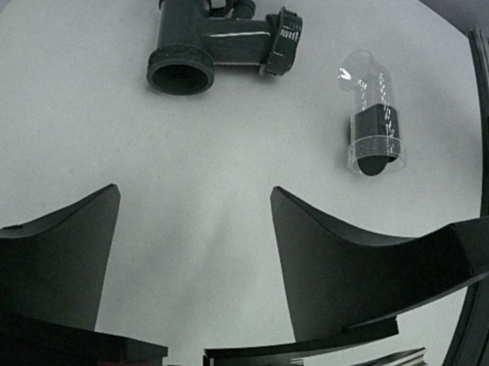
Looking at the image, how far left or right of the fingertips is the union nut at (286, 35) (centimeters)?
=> Approximately 7.4 centimeters to the right.
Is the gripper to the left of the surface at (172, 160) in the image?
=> no
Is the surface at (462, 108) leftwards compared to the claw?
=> no
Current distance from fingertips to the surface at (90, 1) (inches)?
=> Something like 10.7 inches.
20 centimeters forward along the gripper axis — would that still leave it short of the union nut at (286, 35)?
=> no
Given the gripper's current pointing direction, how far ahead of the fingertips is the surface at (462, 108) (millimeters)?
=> That'd be 156 millimeters.
